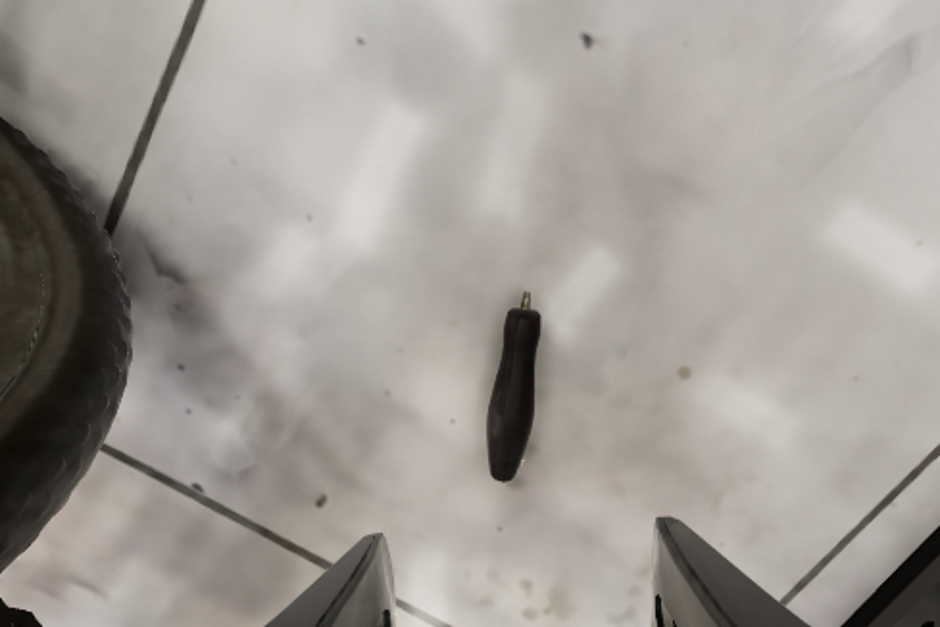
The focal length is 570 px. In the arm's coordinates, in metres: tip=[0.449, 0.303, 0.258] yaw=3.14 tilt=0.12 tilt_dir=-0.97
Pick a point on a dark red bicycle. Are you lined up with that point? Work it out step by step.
Dark red bicycle: at (25, 439)
Going straight down, the gripper lands at: (540, 297)
Gap right in the picture ≈ -0.139 m
Gap up in the picture ≈ -0.003 m
Picture right, in the arm's axes = (cos(yaw), sin(yaw)) = (cos(3.14), sin(3.14)) = (-1.000, 0.002)
Picture up, in the arm's axes = (-sin(yaw), cos(yaw)) = (-0.002, -1.000)
Move = gap right × picture right + gap up × picture up = -0.139 × (-1.000, 0.002) + (-0.003) × (-0.002, -1.000) = (0.139, 0.003) m
New position = tip + move = (0.449, 0.303) + (0.139, 0.003) = (0.588, 0.306) m
Distance to move = √(0.139² + 0.003²) = 0.139 m
Lined up (within 0.02 m)? 0.139 ≥ 0.02, so no
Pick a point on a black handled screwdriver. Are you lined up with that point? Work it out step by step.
Black handled screwdriver: at (500, 443)
Going straight down, the gripper lands at: (540, 297)
Gap right in the picture ≈ -0.022 m
Gap up in the picture ≈ -0.066 m
Picture right, in the arm's axes = (cos(yaw), sin(yaw)) = (cos(3.14), sin(3.14)) = (-1.000, 0.002)
Picture up, in the arm's axes = (-sin(yaw), cos(yaw)) = (-0.002, -1.000)
Move = gap right × picture right + gap up × picture up = -0.022 × (-1.000, 0.002) + (-0.066) × (-0.002, -1.000) = (0.022, 0.066) m
New position = tip + move = (0.449, 0.303) + (0.022, 0.066) = (0.471, 0.369) m
Distance to move = √(0.022² + 0.066²) = 0.070 m
Lined up (within 0.02 m)? 0.070 ≥ 0.02, so no
